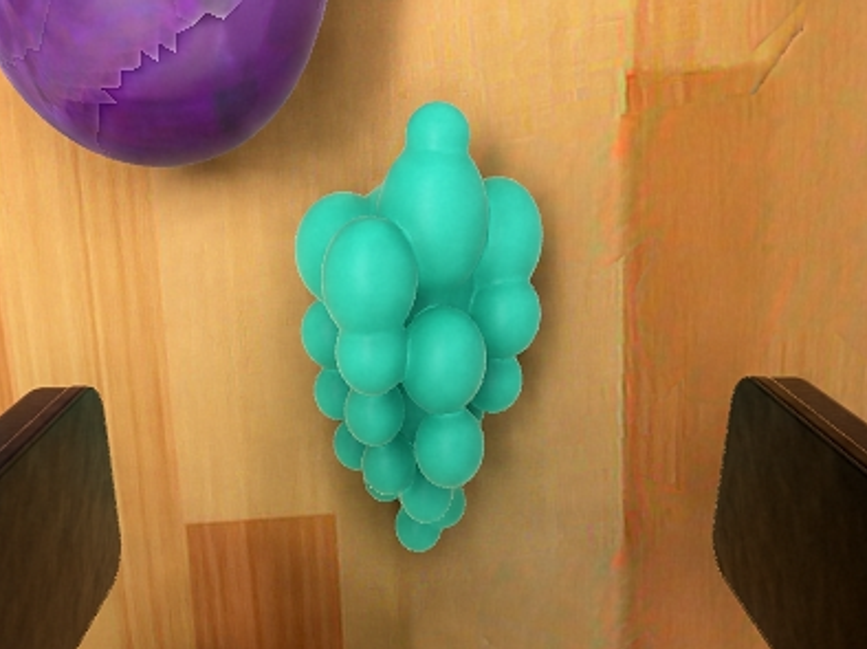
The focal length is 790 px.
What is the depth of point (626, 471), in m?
0.16
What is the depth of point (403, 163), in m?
0.12
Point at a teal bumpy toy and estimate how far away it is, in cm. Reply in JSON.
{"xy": [405, 293], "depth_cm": 11.6}
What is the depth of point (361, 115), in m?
0.15
